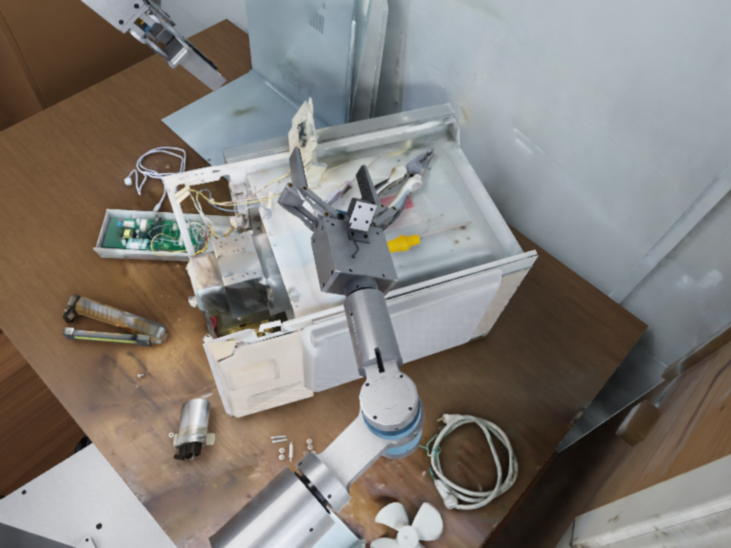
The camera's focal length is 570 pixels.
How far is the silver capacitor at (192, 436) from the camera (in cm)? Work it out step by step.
Actual size ≈ 9.1 cm
Opposite edges: (187, 401), (195, 456)
Apparent size = √((195 - 187)² + (456 - 401)²) = 56 px
Depth = focal length · actual size / apparent size = 570 · 9.1 / 56 = 92.6 cm
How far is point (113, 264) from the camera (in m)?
1.112
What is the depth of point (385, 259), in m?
0.660
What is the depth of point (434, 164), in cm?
93.9
